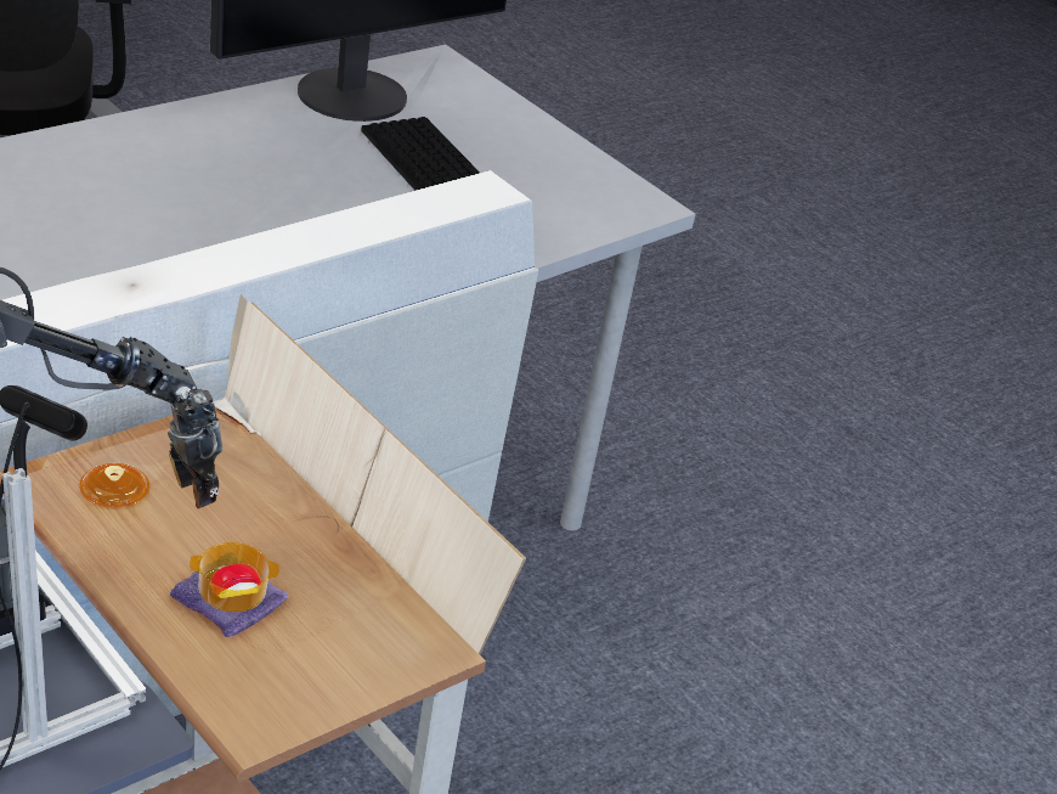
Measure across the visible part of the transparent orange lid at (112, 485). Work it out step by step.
Real size: about 8.8 cm
Edges: (79, 485), (149, 485)
Apparent size = 149 - 79 = 70 px
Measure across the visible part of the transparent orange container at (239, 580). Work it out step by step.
Real size: about 9.3 cm
Edges: (198, 554), (264, 596)
Apparent size = sqrt((264 - 198)^2 + (596 - 554)^2) = 78 px
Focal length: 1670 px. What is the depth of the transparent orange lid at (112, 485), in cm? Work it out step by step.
Depth = focal length * real size / apparent size = 1670 * 8.8 / 70 = 209.9 cm
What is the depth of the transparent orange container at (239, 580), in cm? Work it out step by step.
Depth = focal length * real size / apparent size = 1670 * 9.3 / 78 = 199.1 cm
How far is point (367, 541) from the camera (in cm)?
211.5
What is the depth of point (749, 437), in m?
3.619
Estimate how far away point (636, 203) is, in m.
2.861
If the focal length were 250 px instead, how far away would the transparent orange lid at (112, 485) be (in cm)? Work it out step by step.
Depth = focal length * real size / apparent size = 250 * 8.8 / 70 = 31.4 cm
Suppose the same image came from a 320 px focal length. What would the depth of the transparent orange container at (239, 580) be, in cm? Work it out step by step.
Depth = focal length * real size / apparent size = 320 * 9.3 / 78 = 38.2 cm
